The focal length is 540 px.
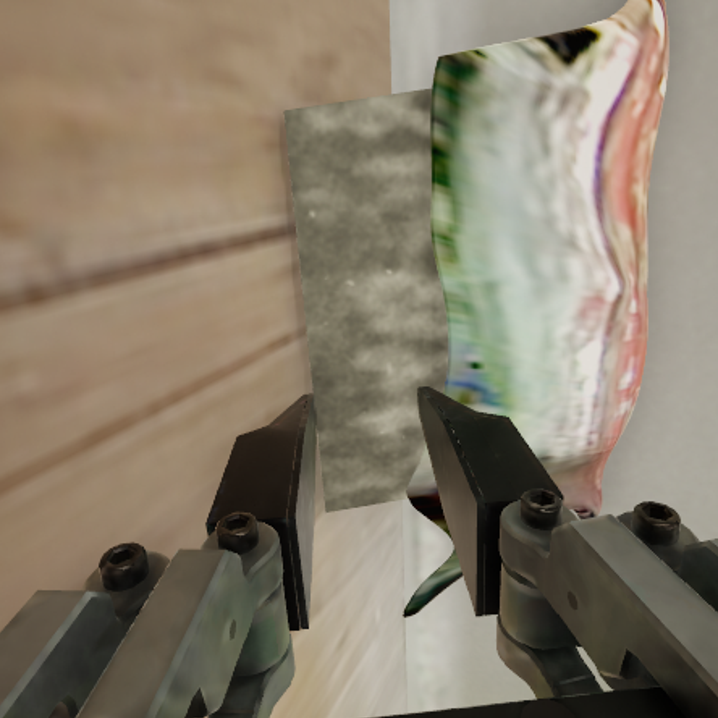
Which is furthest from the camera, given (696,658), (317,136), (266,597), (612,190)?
(612,190)

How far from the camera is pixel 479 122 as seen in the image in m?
0.119

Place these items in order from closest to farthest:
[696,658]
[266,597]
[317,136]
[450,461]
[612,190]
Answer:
1. [696,658]
2. [266,597]
3. [450,461]
4. [317,136]
5. [612,190]

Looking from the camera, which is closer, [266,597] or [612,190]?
[266,597]

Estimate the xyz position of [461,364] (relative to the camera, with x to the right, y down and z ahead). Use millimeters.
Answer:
(25, 1, 134)

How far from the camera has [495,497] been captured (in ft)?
0.256

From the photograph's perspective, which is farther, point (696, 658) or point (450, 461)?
point (450, 461)

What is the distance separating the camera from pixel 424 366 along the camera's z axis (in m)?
0.139

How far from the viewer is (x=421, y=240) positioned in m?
0.128

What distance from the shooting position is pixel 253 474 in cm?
8.7

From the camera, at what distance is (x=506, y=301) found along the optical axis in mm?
133

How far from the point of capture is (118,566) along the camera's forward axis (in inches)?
2.46

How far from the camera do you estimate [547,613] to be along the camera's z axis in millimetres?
69

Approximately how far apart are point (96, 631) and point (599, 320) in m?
0.132

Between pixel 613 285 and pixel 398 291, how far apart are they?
0.190ft

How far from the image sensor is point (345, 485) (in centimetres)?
14.9

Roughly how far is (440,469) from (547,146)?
8.0 cm

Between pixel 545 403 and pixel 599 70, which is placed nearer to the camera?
pixel 599 70

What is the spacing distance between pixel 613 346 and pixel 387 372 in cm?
6.4

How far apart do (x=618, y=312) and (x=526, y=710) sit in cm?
12.2

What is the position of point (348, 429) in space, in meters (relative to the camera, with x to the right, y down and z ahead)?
(-0.003, 0.018, 0.143)

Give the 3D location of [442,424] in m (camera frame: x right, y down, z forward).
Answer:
(0.016, 0.012, 0.102)
